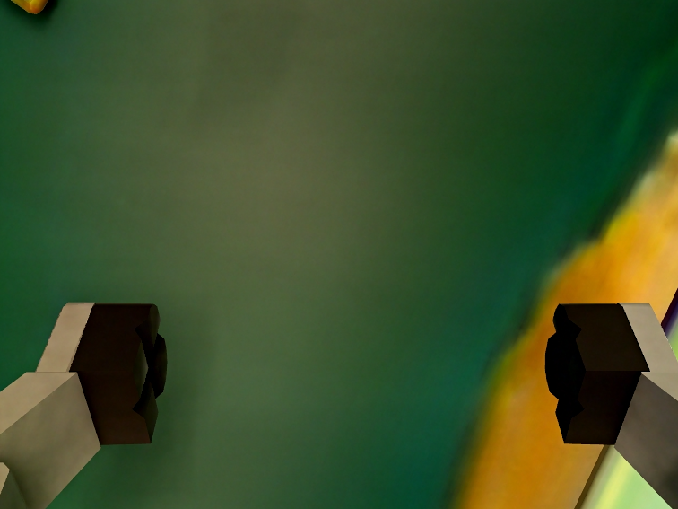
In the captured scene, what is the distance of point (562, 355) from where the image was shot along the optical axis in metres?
0.129

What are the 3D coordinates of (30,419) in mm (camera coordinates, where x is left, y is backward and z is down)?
(43, -107, 23)

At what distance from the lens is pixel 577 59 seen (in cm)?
16.3

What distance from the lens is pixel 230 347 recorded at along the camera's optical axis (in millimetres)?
182

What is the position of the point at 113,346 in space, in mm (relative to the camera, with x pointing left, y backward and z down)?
(35, -117, 14)

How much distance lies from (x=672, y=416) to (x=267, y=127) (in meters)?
0.101

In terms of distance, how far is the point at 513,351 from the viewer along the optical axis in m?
0.181

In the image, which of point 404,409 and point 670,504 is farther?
point 404,409

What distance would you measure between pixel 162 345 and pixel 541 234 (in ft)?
0.293

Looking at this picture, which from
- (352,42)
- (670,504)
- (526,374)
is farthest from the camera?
(526,374)

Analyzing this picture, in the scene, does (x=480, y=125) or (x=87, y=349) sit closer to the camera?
(x=87, y=349)

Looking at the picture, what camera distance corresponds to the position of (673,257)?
0.175 meters

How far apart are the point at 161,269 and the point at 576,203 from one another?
0.096 meters

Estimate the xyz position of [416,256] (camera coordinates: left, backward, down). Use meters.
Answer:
(-0.018, -0.175, 0.000)

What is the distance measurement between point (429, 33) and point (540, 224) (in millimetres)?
49

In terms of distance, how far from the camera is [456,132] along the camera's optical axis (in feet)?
0.550

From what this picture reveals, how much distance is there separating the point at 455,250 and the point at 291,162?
1.67 inches

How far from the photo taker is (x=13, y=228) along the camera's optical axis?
175mm

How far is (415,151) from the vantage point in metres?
0.169

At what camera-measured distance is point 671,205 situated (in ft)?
0.562

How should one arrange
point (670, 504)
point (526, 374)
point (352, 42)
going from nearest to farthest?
point (670, 504)
point (352, 42)
point (526, 374)

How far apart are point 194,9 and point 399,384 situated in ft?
0.320
